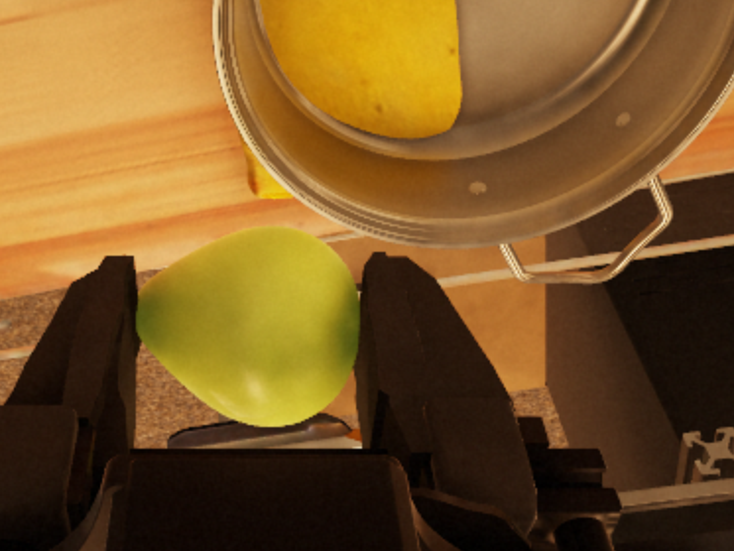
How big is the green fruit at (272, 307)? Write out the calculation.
Physical size: about 3.4 cm
Edge pixels: (189, 391), (332, 247)
Apparent size = sqrt((332 - 189)^2 + (391 - 247)^2) = 203 px
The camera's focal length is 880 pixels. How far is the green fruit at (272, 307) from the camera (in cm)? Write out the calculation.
Depth = focal length * physical size / apparent size = 880 * 3.4 / 203 = 14.7 cm
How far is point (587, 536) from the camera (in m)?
0.115
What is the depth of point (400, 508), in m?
0.082
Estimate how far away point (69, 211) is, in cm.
22.8
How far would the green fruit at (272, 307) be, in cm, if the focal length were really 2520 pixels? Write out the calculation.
Depth = focal length * physical size / apparent size = 2520 * 3.4 / 203 = 42.2 cm
